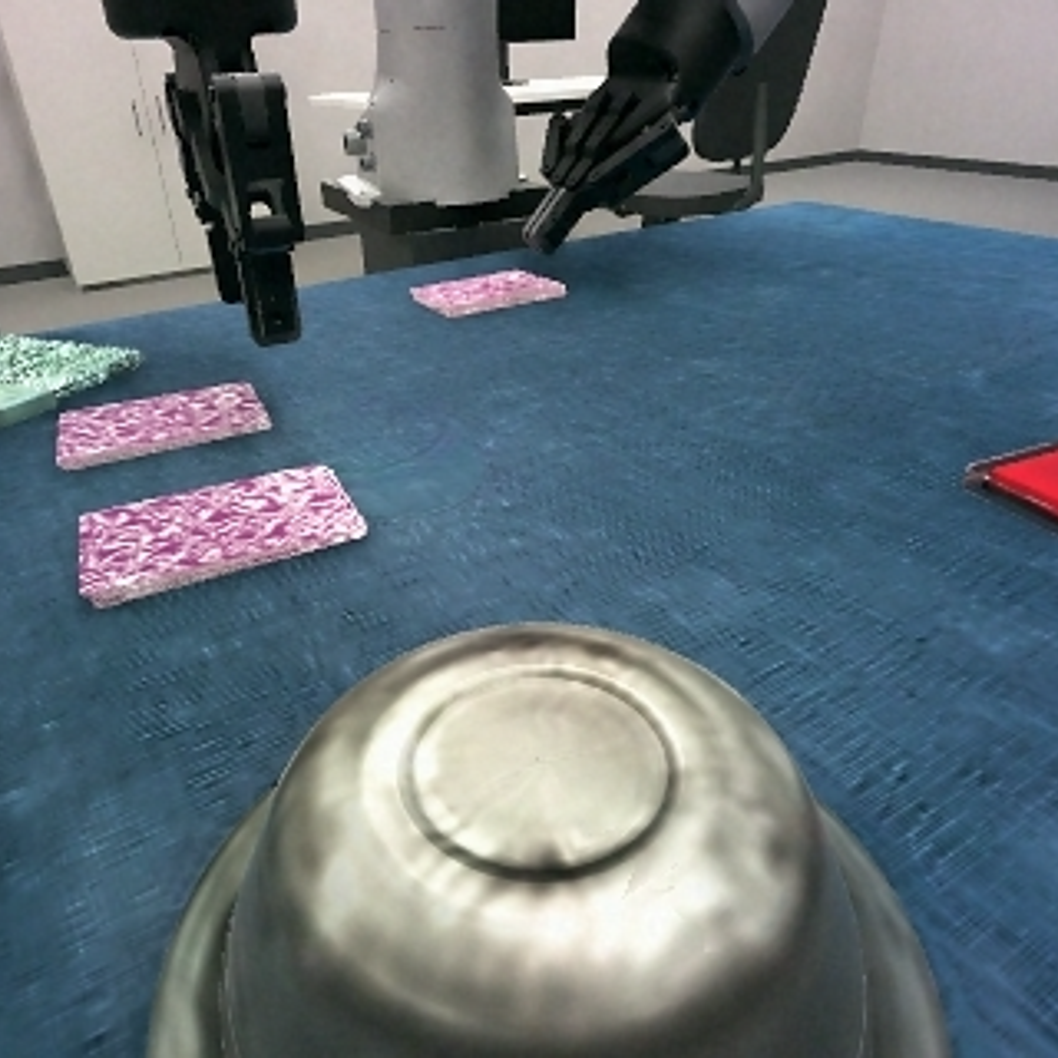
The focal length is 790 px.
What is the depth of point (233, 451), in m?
0.34
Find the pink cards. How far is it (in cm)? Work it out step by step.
Pixel: (213, 411)
Opposite edges: (56, 443), (260, 400)
Size in the image = √((260 - 56)² + (443 - 400)²) = 208 px
Actual size ≈ 8.9 cm
Distance from the camera = focal length · actual size / size in the image = 790 · 8.9 / 208 = 33.8 cm
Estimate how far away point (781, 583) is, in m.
0.24
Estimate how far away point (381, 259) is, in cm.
80.6
